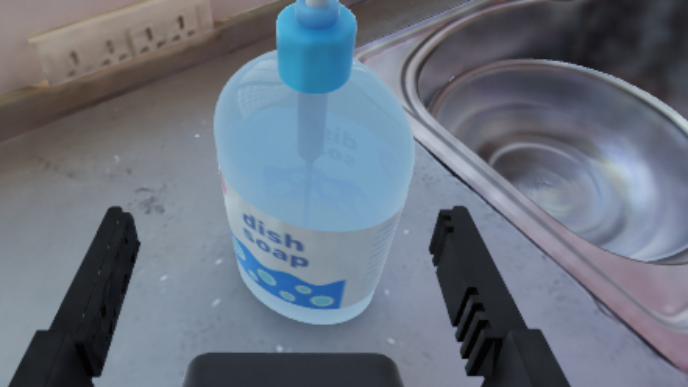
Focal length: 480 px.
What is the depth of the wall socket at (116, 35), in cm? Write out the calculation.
True span: about 18.2 cm
Edge pixels: (37, 62), (210, 4)
Span in pixels = sqrt((210 - 37)^2 + (62 - 4)^2) = 182 px
Distance from the camera = focal length * true span / span in pixels = 480 * 18.2 / 182 = 48.0 cm
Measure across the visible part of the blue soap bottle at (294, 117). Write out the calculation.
True span: about 9.5 cm
Edge pixels: (213, 133), (397, 99)
Span in pixels = sqrt((397 - 213)^2 + (133 - 99)^2) = 187 px
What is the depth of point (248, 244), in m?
0.30
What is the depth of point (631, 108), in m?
0.65
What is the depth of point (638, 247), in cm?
55.6
